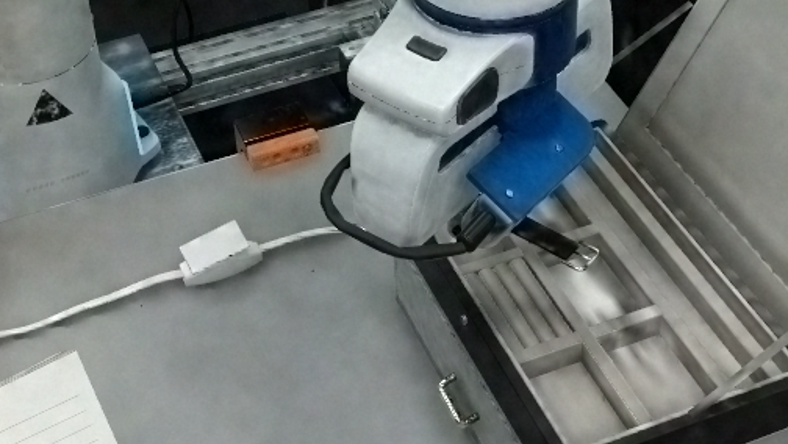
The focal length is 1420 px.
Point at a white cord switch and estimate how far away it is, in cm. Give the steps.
Location: (224, 246)
Opposite edges: (183, 273), (247, 240)
Apparent size = sqrt((247 - 183)**2 + (273 - 240)**2) = 72 px
Real size ~ 5.1 cm
Distance = focal length * real size / apparent size = 1420 * 5.1 / 72 = 100.6 cm
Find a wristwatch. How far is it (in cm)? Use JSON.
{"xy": [546, 241], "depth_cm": 81.1}
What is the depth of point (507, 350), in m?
0.810
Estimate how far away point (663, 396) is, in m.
0.804
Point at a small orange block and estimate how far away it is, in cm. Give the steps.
Location: (297, 143)
Opposite edges: (248, 159), (318, 139)
Apparent size = sqrt((318 - 248)**2 + (159 - 139)**2) = 73 px
Real size ~ 5.8 cm
Distance = focal length * real size / apparent size = 1420 * 5.8 / 73 = 112.8 cm
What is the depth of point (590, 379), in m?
0.816
